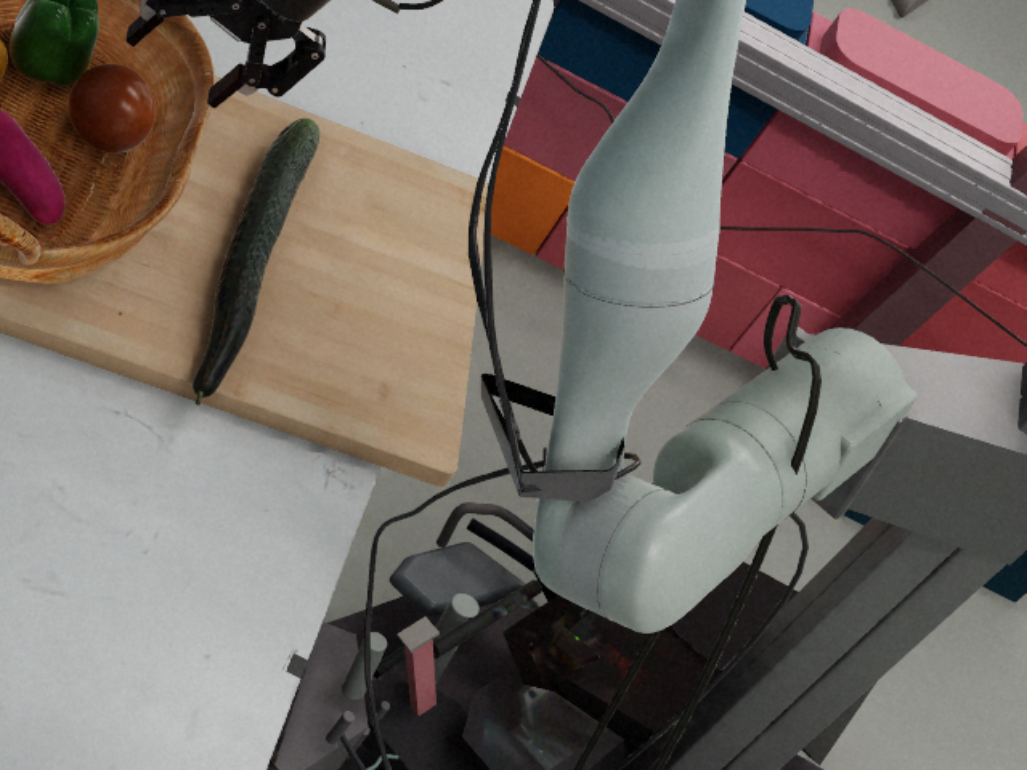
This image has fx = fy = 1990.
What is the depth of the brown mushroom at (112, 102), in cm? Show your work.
Real size ≈ 7.2 cm
Edge pixels: (112, 64), (112, 152)
Size in pixels = 152 - 64 = 88 px
Depth = focal length · real size / size in pixels = 1990 · 7.2 / 88 = 162.8 cm
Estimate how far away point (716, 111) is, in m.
1.138
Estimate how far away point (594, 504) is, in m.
1.271
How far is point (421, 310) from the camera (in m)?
1.703
